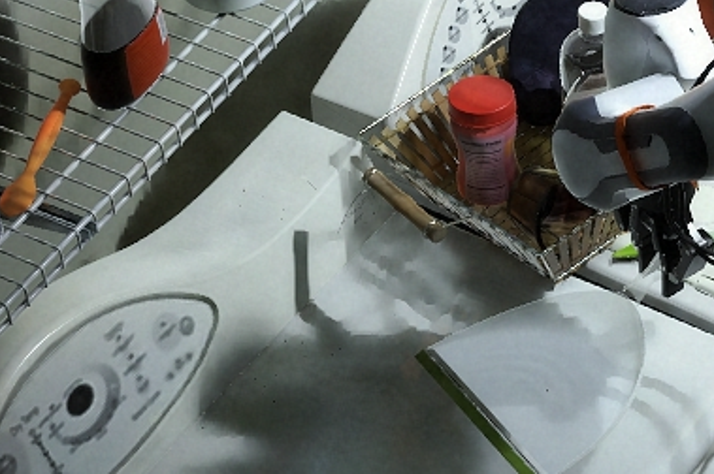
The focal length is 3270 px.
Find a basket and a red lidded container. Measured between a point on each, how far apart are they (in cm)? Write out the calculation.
Basket: at (381, 185), depth ≈ 311.7 cm
Red lidded container: at (490, 175), depth ≈ 323.7 cm
Difference in the image plane ≈ 10.2 cm
Depth difference = 323.7 − 311.7 = 12.0 cm
Straight-line distance = √(difference in the image plane² + depth difference²) = √(10.2² + 12.0²) = 15.7 cm
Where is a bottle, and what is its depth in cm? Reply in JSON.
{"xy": [123, 66], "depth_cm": 292.8}
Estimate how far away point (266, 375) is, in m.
3.13
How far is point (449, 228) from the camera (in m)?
3.28
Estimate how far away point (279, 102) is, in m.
3.80
